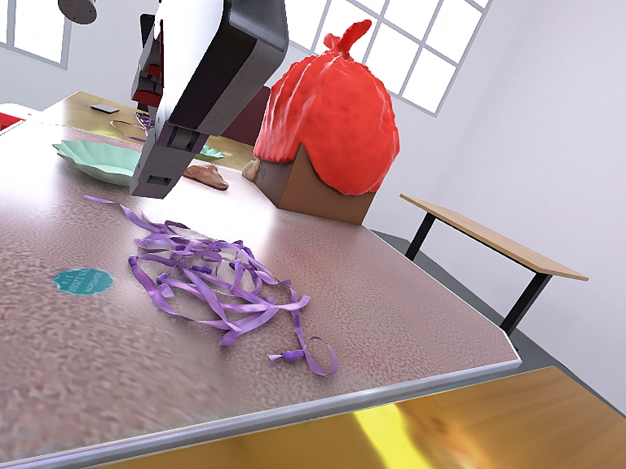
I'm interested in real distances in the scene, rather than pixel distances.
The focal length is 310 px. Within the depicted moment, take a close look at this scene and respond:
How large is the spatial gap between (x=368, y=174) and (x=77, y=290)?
25.39 inches

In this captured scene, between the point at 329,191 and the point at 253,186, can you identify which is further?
the point at 253,186

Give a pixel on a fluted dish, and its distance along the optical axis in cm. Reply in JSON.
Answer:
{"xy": [95, 159], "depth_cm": 59.4}

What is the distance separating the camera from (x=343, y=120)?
72.4 cm

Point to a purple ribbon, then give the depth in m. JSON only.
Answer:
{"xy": [200, 295], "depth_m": 0.336}

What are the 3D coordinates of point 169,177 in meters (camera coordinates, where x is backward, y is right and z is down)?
(-0.319, -0.150, -0.059)

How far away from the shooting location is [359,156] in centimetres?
74.0

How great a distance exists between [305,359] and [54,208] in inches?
15.02

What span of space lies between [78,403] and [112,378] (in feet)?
0.083

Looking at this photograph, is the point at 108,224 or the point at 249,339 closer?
the point at 249,339

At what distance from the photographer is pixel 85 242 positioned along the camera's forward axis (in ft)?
1.185

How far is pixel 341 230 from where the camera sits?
2.672 feet

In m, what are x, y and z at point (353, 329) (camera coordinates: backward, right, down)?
(-0.402, 0.053, 0.125)

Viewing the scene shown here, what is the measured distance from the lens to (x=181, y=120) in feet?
0.742

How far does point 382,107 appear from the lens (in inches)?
29.53

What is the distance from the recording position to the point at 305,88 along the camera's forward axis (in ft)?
2.409

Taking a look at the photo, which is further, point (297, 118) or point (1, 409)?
point (297, 118)

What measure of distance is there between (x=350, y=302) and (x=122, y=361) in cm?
30.8

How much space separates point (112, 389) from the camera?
0.218 m
